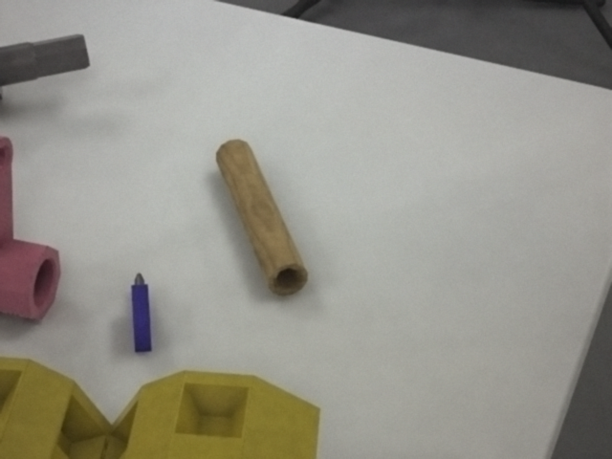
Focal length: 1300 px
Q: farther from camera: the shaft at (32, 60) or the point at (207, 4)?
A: the point at (207, 4)
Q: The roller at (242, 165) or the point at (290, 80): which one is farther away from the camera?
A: the point at (290, 80)
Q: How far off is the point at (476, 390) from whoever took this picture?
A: 532 mm
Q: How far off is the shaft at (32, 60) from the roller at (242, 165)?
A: 130 mm
